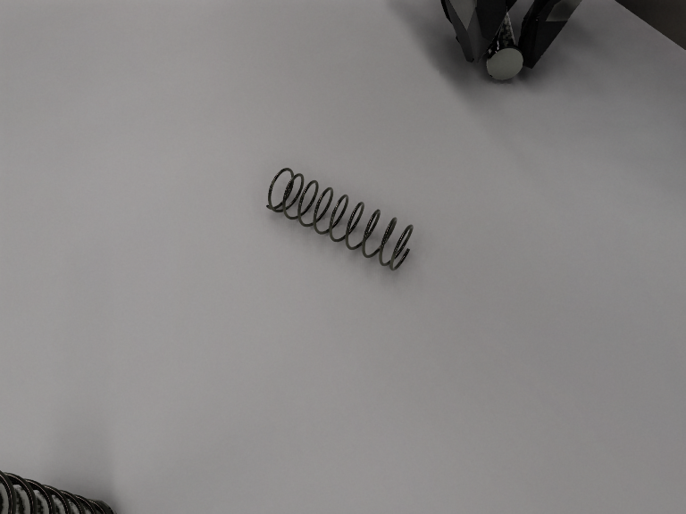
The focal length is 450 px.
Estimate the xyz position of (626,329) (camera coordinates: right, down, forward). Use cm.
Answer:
(8.6, 2.2, 13.7)

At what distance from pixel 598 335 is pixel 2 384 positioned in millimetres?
172

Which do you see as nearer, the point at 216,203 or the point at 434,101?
the point at 216,203

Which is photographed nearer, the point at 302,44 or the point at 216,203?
the point at 216,203

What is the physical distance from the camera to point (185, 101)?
0.201 metres

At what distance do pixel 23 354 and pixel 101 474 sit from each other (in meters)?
0.045

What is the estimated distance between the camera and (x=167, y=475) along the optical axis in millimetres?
113

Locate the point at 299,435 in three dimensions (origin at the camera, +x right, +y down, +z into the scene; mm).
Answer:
(-11, 47, 119)

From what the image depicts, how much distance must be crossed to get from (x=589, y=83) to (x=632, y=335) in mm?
132

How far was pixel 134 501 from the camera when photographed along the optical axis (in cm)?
10.9

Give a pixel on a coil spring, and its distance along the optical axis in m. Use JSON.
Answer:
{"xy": [302, 223], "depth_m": 0.153}

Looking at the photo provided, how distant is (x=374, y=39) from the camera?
23.2 centimetres

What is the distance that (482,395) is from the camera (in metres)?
0.125

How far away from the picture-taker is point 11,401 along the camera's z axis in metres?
0.123

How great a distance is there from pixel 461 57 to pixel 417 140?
0.222 ft

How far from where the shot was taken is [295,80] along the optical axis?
0.211m

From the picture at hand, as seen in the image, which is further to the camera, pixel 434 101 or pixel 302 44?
pixel 302 44

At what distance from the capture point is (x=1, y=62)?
0.715 feet
